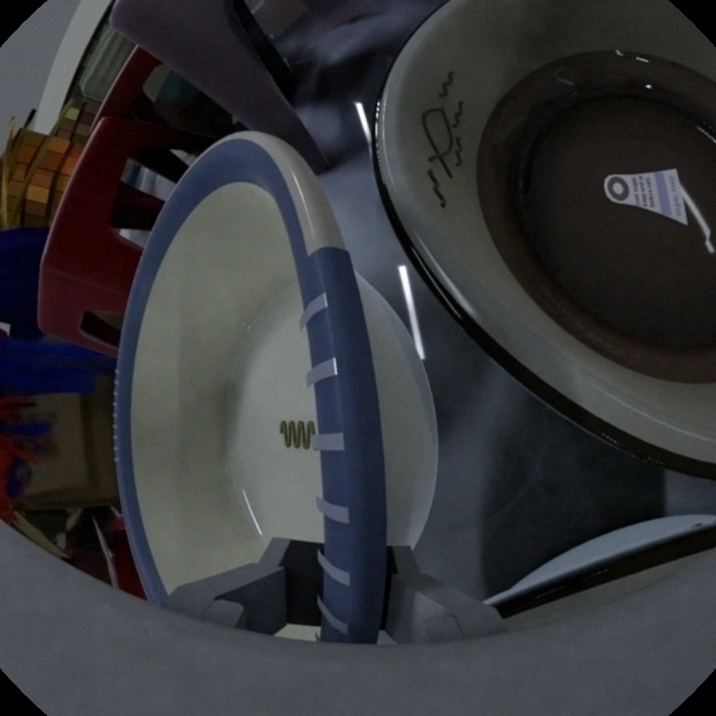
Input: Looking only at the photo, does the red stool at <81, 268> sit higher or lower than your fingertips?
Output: The red stool at <81, 268> is higher in the photo.
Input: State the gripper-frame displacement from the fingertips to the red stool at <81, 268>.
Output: 29.6 cm to the left, 16.7 cm up and 16.6 cm forward, gripper frame.
